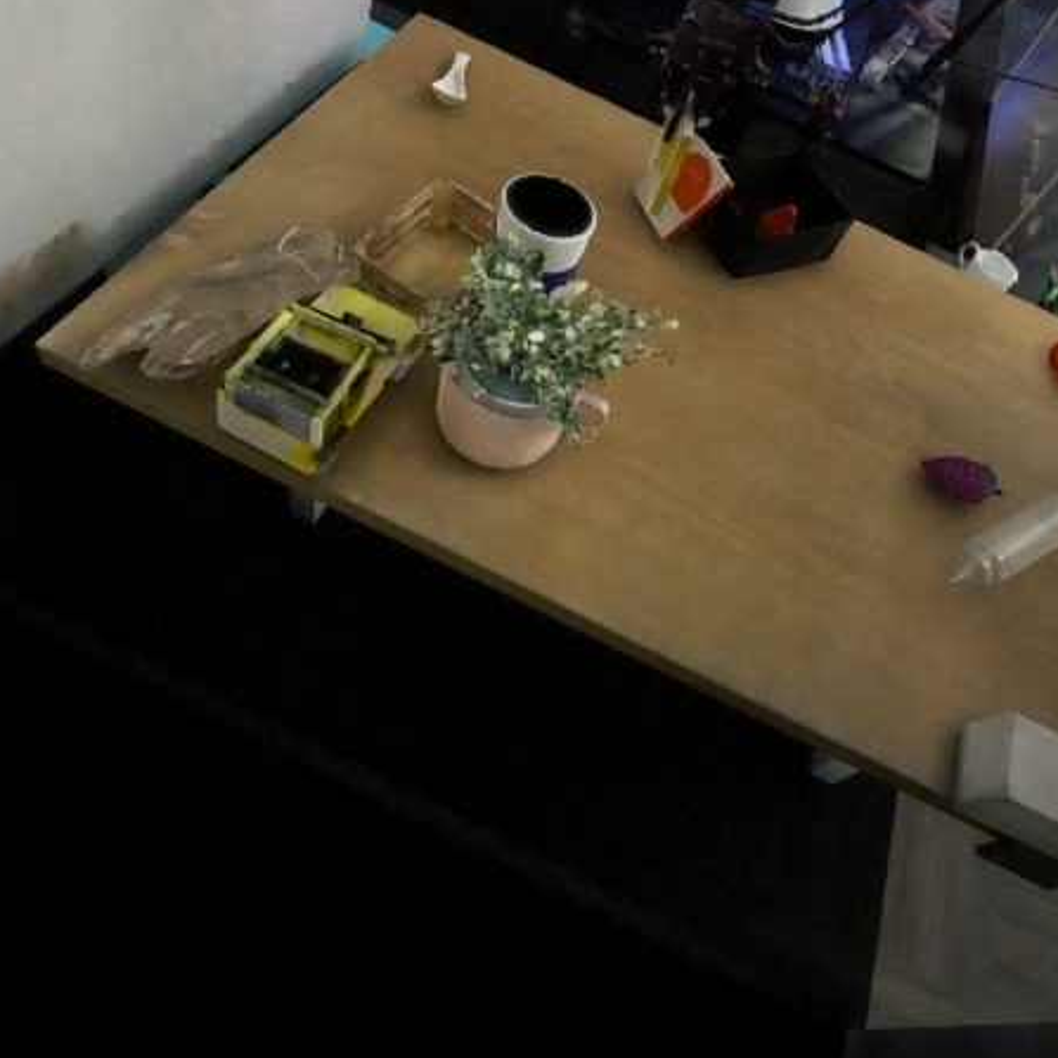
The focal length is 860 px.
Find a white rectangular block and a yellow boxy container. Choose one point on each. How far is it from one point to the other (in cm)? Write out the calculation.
White rectangular block: pixel (1056, 803), depth: about 68.4 cm
Yellow boxy container: pixel (306, 427), depth: about 66.8 cm
Offset in the image plane: about 66.6 cm
Depth offset = 68.4 - 66.8 = 1.6 cm
Straight-line distance = sqrt(offset in the image plane^2 + depth offset^2) = sqrt(66.6^2 + 1.6^2) = 66.6 cm
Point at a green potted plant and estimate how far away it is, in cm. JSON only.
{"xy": [529, 377], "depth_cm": 68.3}
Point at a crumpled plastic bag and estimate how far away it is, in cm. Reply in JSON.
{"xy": [207, 304], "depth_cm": 74.8}
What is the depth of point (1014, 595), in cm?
87.0
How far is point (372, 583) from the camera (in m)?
1.499
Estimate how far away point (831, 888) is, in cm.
140.3
